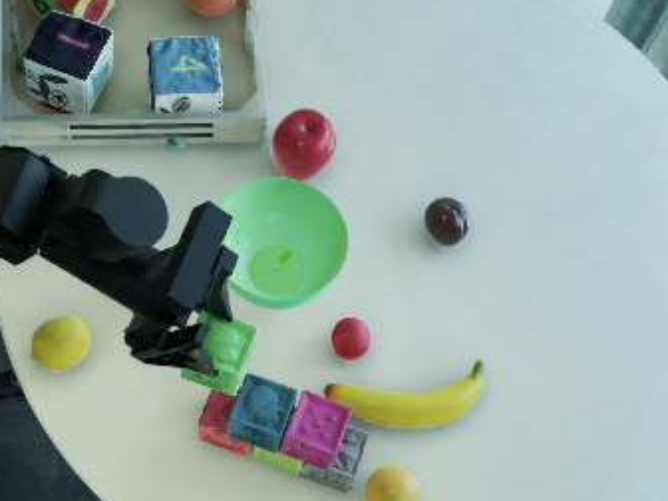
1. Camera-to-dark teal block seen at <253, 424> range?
3.6ft.
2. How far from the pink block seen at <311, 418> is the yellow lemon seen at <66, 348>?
Roughly 0.9ft.
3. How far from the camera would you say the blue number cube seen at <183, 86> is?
I'd say 4.2ft.
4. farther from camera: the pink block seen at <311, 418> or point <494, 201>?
Looks like point <494, 201>.
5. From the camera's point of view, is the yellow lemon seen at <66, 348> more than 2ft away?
yep
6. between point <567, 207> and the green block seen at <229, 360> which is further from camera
The more distant is point <567, 207>.
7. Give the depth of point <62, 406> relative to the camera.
About 3.9ft.
